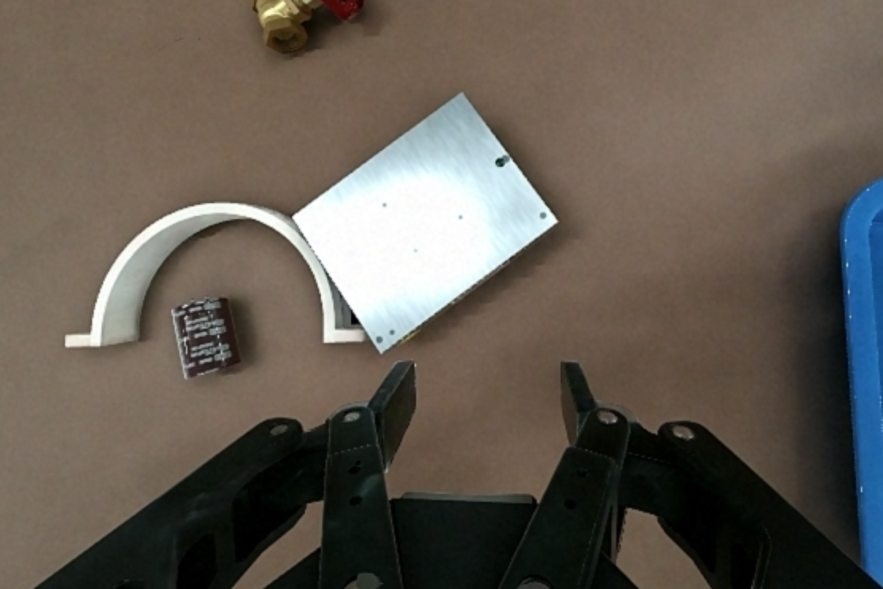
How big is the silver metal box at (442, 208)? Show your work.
Actual span ≈ 12.8 cm
Opposite edges: (337, 287), (511, 158)
Span in pixels = sqrt((511 - 337)^2 + (287 - 158)^2) = 217 px
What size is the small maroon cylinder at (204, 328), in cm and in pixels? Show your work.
Actual span ≈ 4.5 cm
Opposite edges: (199, 301), (213, 371)
Span in pixels = sqrt((213 - 199)^2 + (371 - 301)^2) = 71 px
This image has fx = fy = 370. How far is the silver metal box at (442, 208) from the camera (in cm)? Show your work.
Depth = focal length * actual span / span in pixels = 370 * 12.8 / 217 = 21.8 cm
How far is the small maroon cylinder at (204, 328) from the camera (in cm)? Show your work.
Depth = focal length * actual span / span in pixels = 370 * 4.5 / 71 = 23.5 cm
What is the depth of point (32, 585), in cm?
25.2
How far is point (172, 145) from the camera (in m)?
0.277
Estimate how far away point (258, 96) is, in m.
0.277
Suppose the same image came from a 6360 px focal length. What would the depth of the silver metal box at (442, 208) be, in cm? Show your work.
Depth = focal length * actual span / span in pixels = 6360 * 12.8 / 217 = 375.2 cm
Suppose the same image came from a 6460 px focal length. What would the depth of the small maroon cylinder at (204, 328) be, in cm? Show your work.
Depth = focal length * actual span / span in pixels = 6460 * 4.5 / 71 = 409.4 cm
